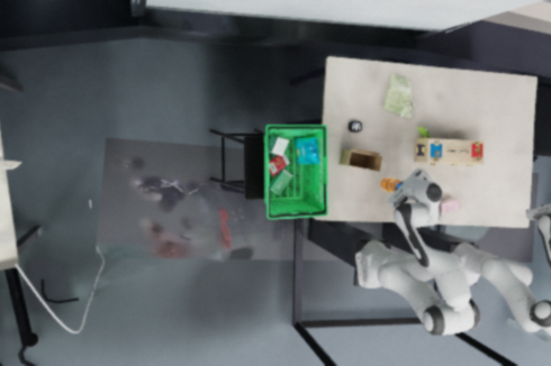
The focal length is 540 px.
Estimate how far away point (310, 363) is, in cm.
329.3
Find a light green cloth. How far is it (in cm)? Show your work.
Position in the image: (399, 95)
Opposite edges: (397, 113), (405, 79)
Size in pixels = sqrt((405 - 397)**2 + (113 - 79)**2) = 35 px
Real size ~ 16.8 cm
Depth = focal length * real size / size in pixels = 540 * 16.8 / 35 = 259.2 cm
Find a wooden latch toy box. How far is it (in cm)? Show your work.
Position in the image: (458, 151)
Opposite edges: (415, 143), (483, 156)
Size in pixels = sqrt((483 - 415)**2 + (156 - 143)**2) = 69 px
Real size ~ 34.2 cm
Depth = focal length * real size / size in pixels = 540 * 34.2 / 69 = 267.7 cm
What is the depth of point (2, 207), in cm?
205.8
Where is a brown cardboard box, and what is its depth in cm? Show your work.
Position in the image: (352, 161)
Opposite edges: (340, 154), (380, 162)
Size in pixels = sqrt((380 - 340)**2 + (162 - 154)**2) = 41 px
Real size ~ 19.4 cm
Depth = focal length * real size / size in pixels = 540 * 19.4 / 41 = 255.5 cm
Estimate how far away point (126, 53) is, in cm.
292.2
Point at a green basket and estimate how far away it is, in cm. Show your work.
Position in the image: (315, 183)
Opposite edges: (296, 124), (296, 217)
Size in pixels = 217 - 124 = 93 px
Real size ~ 40.1 cm
Depth = focal length * real size / size in pixels = 540 * 40.1 / 93 = 232.8 cm
